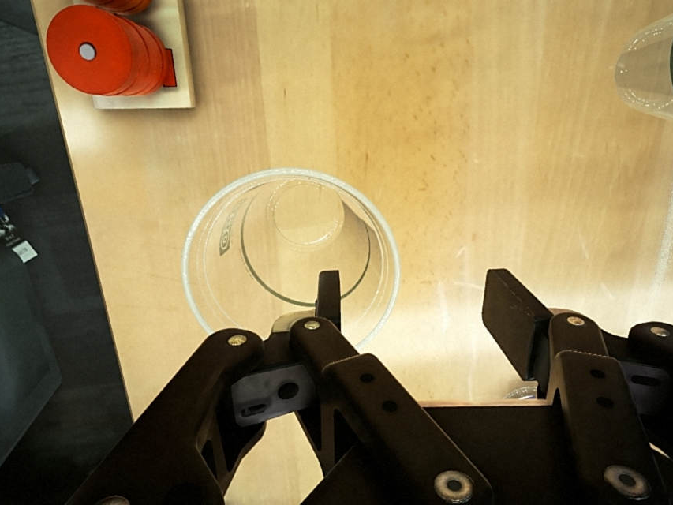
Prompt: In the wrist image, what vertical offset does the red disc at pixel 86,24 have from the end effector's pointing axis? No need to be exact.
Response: up by 10 centimeters

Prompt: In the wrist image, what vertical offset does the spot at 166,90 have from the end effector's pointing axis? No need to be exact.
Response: up by 7 centimeters

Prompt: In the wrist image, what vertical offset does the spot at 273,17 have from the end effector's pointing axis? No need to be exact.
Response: up by 11 centimeters

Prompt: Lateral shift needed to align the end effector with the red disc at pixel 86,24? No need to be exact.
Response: left by 13 centimeters

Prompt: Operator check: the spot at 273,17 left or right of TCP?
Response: left

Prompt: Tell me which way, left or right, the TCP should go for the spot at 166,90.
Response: left

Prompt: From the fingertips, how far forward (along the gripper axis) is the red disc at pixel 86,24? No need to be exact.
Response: 8 centimeters

